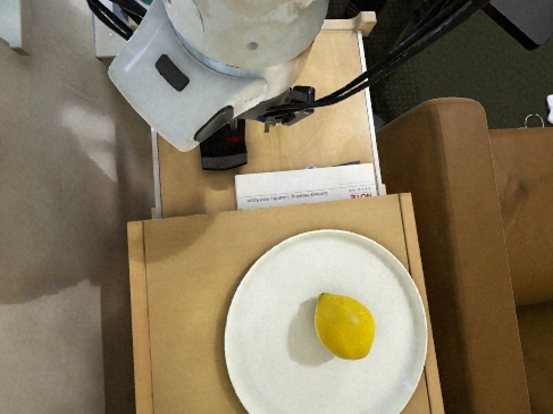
Query: Which object lies further away from the lens, the yellow lemon seen at [340, 324] or pixel [384, 275]?
Result: pixel [384, 275]
Query: What's the z-distance of pixel [153, 133] from the camera (centimeters)? Just the number.
Result: 38.7
Query: Which one is closer to the lens, pixel [453, 199] or pixel [132, 386], in this image?
Result: pixel [453, 199]
Query: Does pixel [69, 141] fall at a range of less than 30cm from the camera? Return a boolean.
Result: False
Query: How far apart, point to point, are pixel [384, 275] and the yellow lemon seen at [340, 324] (centimeters)? Just the number.
Result: 11.2
Query: What's nearer the camera in this picture, pixel [378, 385] or pixel [92, 93]?
Result: pixel [378, 385]
Query: Distance between pixel [92, 93] and pixel [69, 141] please
I need it in centimeters. Just the number.
Result: 11.8
